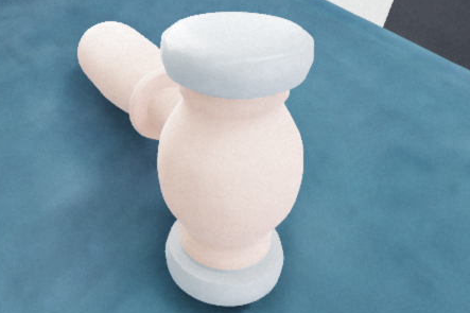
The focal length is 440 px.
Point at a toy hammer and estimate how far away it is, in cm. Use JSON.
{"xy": [213, 149], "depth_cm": 9.3}
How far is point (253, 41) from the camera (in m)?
0.09
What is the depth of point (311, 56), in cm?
8.9
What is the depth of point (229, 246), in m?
0.11
